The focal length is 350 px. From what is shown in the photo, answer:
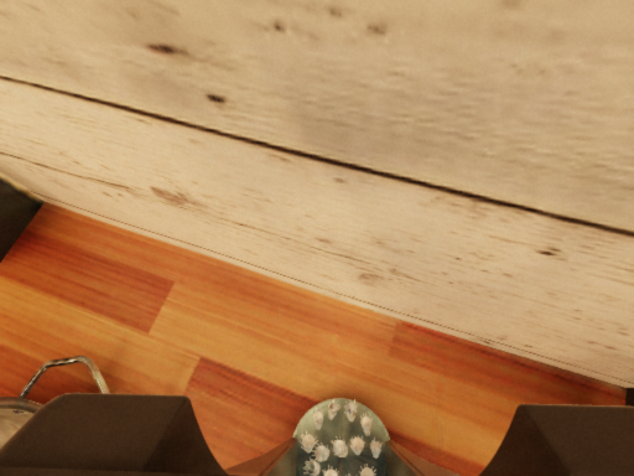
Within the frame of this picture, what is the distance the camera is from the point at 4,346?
0.596 feet

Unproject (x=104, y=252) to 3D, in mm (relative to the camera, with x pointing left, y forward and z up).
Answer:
(119, 199, -8)

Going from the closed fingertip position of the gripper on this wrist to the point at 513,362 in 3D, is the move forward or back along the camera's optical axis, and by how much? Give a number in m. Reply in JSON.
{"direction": "forward", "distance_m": 0.019}

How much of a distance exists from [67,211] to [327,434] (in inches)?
7.59

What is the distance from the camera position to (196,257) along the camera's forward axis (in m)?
0.19

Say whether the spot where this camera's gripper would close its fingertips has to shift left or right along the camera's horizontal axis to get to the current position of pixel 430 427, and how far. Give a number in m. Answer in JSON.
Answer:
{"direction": "right", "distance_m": 0.041}

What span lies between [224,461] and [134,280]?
0.333 feet

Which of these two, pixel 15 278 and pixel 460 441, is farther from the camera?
pixel 15 278

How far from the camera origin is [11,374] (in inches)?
6.92

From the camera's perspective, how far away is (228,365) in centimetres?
17.0

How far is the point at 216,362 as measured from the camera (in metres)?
0.17

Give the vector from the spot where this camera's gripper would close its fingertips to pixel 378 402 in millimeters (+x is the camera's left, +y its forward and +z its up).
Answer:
(-19, 17, 11)

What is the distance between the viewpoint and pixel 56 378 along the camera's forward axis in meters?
0.17

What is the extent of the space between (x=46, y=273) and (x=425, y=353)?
20.6 centimetres

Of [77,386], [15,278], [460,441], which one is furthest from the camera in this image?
[15,278]

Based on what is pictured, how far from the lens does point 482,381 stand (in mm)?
160

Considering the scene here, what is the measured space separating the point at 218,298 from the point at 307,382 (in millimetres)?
62

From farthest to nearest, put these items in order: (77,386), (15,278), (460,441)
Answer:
(15,278)
(77,386)
(460,441)

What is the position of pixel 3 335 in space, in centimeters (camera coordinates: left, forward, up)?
(16.4, 18.4, -5.1)

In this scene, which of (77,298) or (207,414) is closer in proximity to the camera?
(207,414)

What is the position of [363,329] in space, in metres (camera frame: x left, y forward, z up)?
(-0.023, 0.172, -0.044)

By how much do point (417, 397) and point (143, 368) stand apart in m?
0.13

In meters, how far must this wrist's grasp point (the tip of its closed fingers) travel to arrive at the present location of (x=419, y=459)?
0.05

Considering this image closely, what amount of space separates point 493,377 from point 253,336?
113mm

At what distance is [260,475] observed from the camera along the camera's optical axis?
0.09 m

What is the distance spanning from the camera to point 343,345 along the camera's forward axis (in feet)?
0.56
